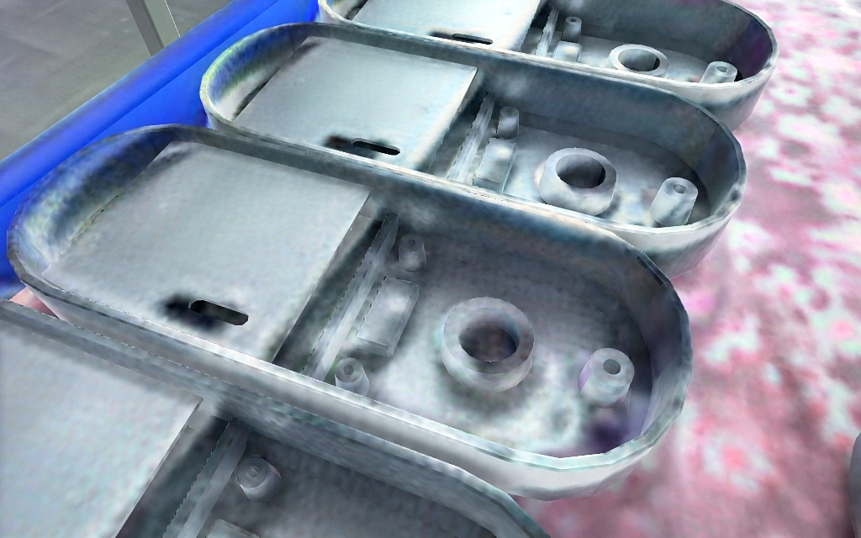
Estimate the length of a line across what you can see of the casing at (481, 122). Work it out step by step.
True size ≈ 17.6 cm
Opposite edges: (235, 42), (738, 207)
Size in pixels = √((738 − 235)² + (207 − 42)²) = 529 px
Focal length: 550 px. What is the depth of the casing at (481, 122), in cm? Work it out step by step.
Distance = focal length × true size / size in pixels = 550 × 17.6 / 529 = 18.3 cm
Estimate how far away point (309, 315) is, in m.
0.15
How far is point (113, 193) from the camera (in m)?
0.17
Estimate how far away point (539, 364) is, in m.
0.14
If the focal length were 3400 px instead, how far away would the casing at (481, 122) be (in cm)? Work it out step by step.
Distance = focal length × true size / size in pixels = 3400 × 17.6 / 529 = 113.1 cm
